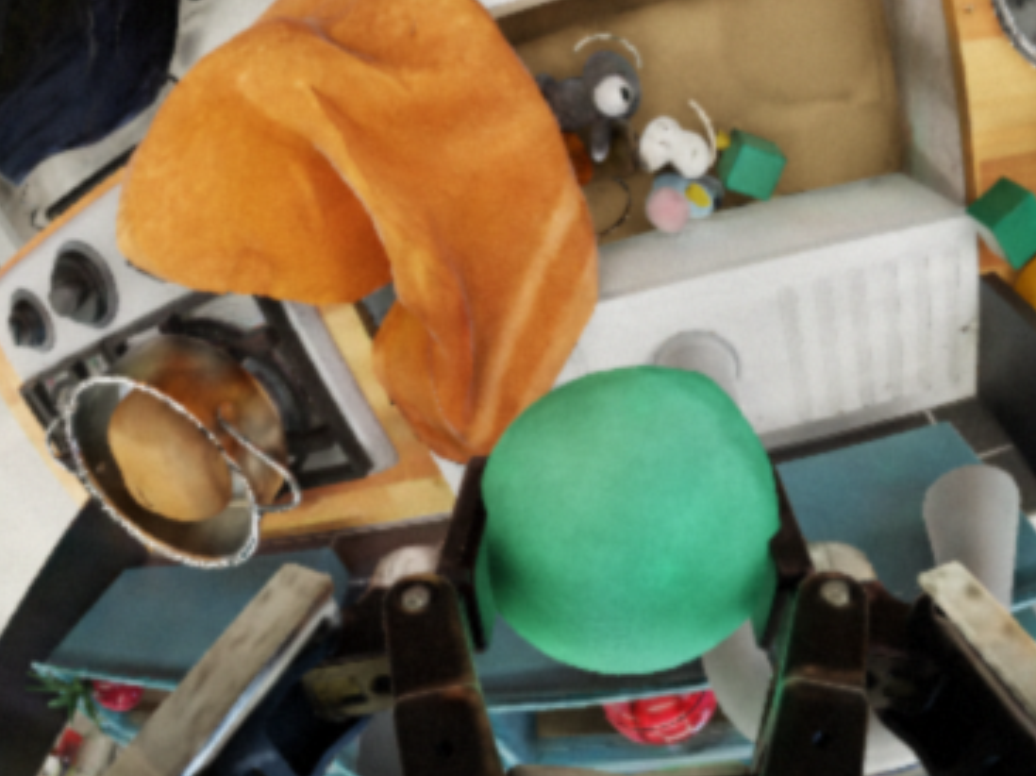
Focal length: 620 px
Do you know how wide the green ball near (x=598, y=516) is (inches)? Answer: 2.0
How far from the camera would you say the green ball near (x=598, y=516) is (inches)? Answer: 3.8
